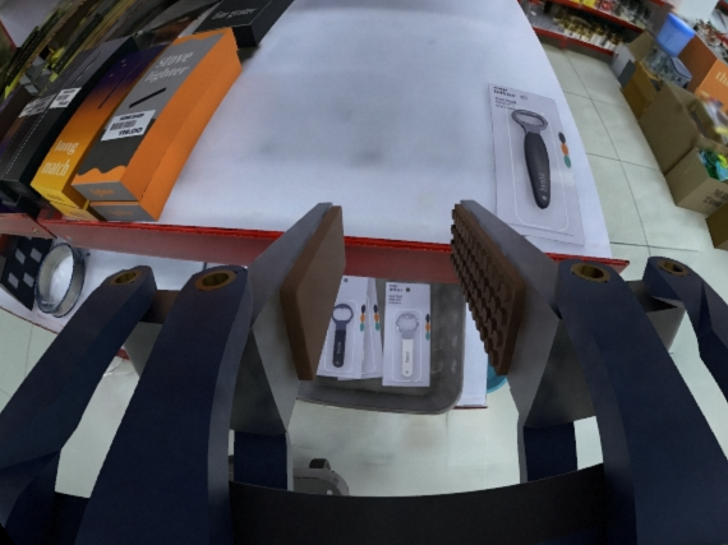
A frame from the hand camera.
Prompt: For alignment with the grey basket at <448, 346>, how should the TCP move across and up or down in its own frame?
Response: right 84 mm, down 265 mm

Prompt: Does the black box at <44, 126> lie closer than 200 mm to the tips of the claw? Write 1 for yes and 0 for no.
Response: 0

Prompt: Which way, up or down in its own camera frame, should the end effector shift to point directly at the long match box at <60, 157>?
Response: up

Prompt: Test item: indicate whether the long match box at <60, 157> is located left or right of the gripper.
Response: left

Prompt: What is the Euclidean distance from the gripper fingertips to the black opener card at <534, 211>?
Response: about 153 mm

Prompt: my fingertips and the stove lighter box at <134, 132>: how far apart?
Response: about 212 mm

Prompt: Can you tell me the distance from the gripper's fingers to the spot at <423, 333>?
Response: about 408 mm

Prompt: In the wrist camera image, does the gripper need to move up or down to point straight at the spot at <443, 287>?
Response: down

